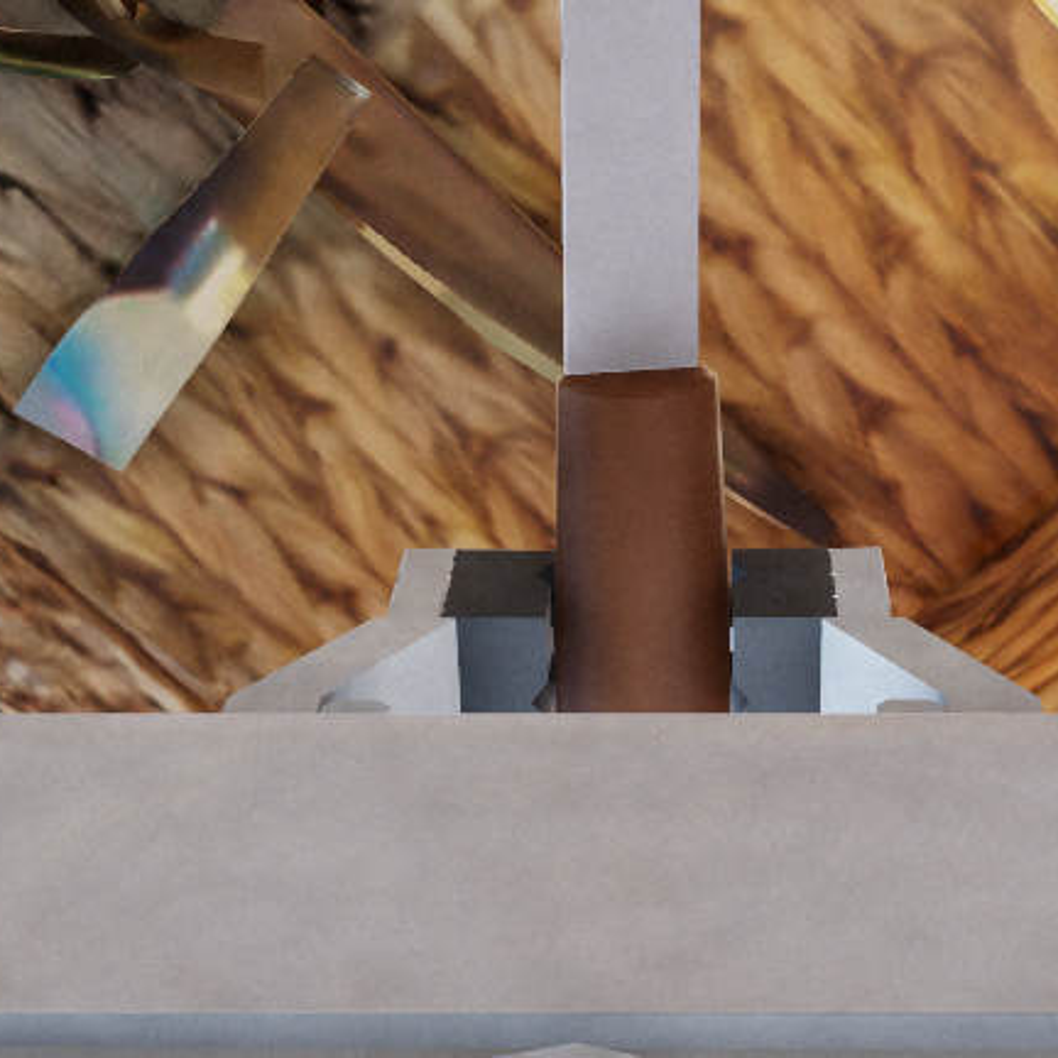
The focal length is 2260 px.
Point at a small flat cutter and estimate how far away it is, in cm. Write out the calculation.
Pixel: (72, 393)
Opposite edges: (157, 226), (247, 291)
Apparent size = sqrt((247 - 157)^2 + (291 - 226)^2) = 111 px
Actual size: about 2.0 cm
Distance from the camera = focal length * actual size / apparent size = 2260 * 2.0 / 111 = 40.7 cm
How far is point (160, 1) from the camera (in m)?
0.422
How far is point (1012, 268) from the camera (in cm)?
44.0
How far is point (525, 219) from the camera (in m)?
0.421
